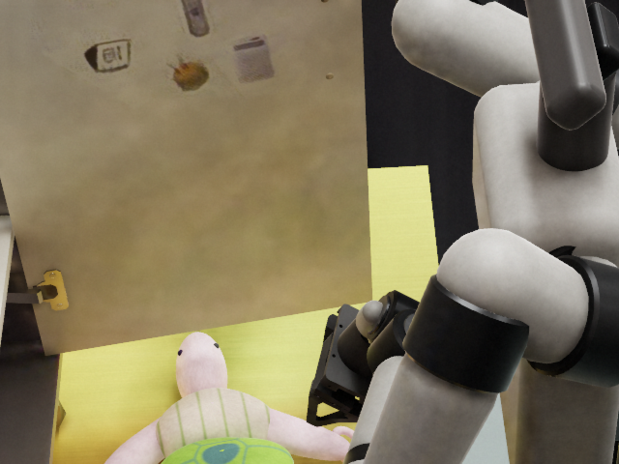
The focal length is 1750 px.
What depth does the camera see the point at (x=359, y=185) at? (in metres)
1.81
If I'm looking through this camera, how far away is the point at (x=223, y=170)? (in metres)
1.76
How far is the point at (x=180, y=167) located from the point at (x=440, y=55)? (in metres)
0.34
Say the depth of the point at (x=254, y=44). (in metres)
1.65
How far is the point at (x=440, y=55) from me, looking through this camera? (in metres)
1.53
